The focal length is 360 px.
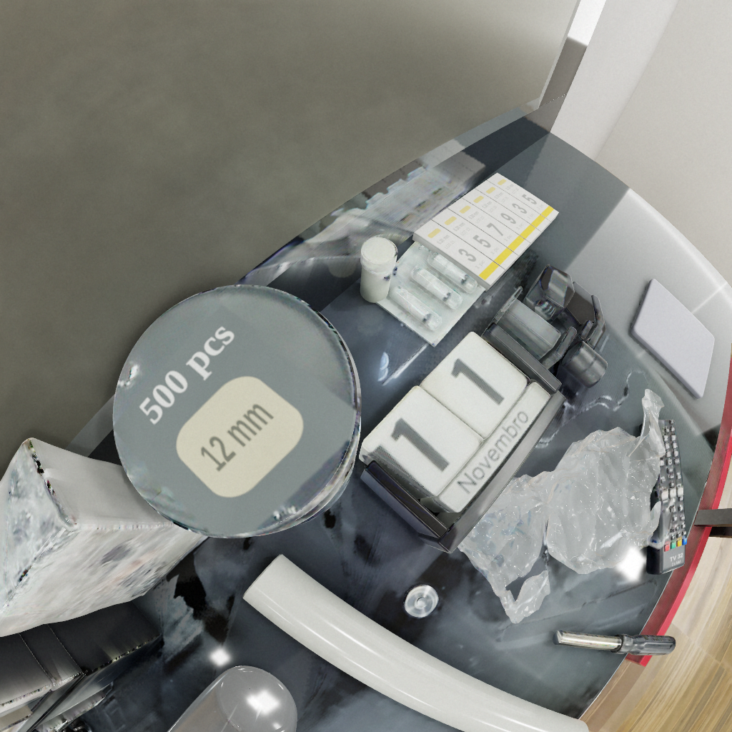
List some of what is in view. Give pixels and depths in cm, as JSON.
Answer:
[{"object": "dark grey holder", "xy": [580, 347], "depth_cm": 28.5}, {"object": "crumpled clear plastic wrap", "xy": [592, 480], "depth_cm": 24.9}]

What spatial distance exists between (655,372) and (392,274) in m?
0.318

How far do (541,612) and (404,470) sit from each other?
0.191 meters

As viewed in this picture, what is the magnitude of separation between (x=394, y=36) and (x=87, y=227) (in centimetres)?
17.2

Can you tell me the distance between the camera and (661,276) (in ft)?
1.246

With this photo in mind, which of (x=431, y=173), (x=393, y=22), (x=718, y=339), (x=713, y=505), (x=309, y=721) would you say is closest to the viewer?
(x=393, y=22)

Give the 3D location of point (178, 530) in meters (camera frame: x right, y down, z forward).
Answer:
(-0.114, 0.100, 0.182)

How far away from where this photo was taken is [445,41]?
15.9 cm

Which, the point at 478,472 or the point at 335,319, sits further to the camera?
the point at 335,319

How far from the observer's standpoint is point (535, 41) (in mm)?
223

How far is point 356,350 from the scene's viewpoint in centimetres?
30.6

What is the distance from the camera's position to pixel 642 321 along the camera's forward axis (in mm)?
331

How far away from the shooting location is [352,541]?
24.6 cm

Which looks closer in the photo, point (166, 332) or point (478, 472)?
point (166, 332)

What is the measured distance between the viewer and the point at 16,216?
0.069 metres

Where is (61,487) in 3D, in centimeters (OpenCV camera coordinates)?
(-11.9, 4.8, 10.0)

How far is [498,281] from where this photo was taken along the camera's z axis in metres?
0.346

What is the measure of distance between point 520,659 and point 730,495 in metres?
2.133
